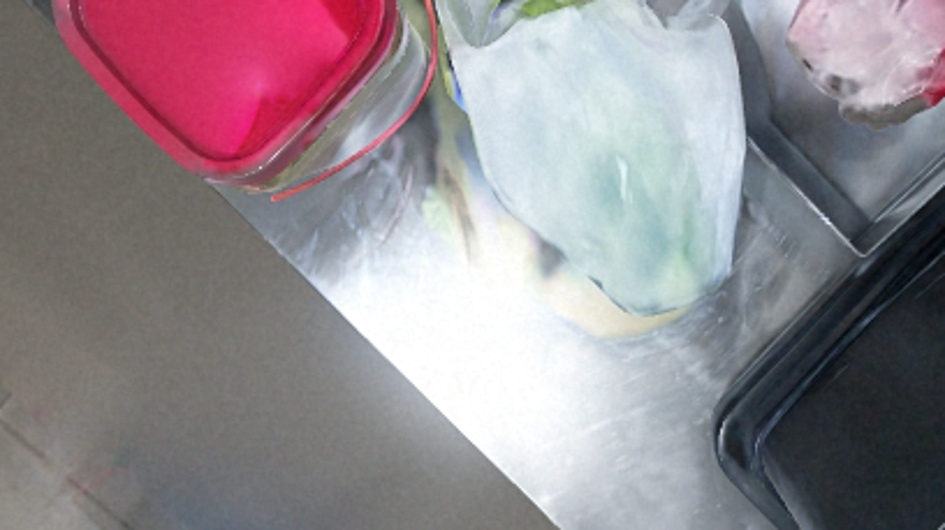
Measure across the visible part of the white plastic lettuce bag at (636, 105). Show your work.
Real size ≈ 20.6 cm
Edges: (468, 113), (743, 100)
Size in pixels = √((743 - 468)² + (113 - 100)²) = 275 px
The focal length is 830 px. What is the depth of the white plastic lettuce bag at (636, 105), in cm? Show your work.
Distance = focal length × real size / size in pixels = 830 × 20.6 / 275 = 62.2 cm
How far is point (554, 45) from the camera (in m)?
0.55
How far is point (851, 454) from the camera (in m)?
0.53
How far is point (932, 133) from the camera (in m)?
0.68
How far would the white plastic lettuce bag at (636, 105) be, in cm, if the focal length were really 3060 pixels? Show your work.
Distance = focal length × real size / size in pixels = 3060 × 20.6 / 275 = 229.2 cm
